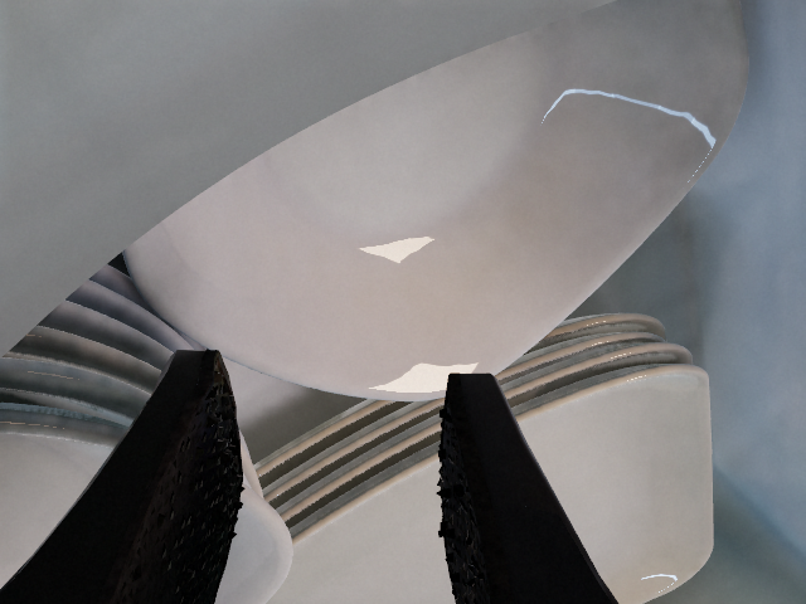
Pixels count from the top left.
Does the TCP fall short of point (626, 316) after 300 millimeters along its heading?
No
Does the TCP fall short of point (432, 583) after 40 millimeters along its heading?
Yes
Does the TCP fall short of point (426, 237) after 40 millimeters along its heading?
Yes
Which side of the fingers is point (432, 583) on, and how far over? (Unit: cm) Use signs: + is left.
-2.1
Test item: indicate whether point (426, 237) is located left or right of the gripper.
right
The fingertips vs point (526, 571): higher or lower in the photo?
Higher
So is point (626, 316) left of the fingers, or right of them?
right
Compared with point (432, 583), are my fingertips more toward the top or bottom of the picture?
Top
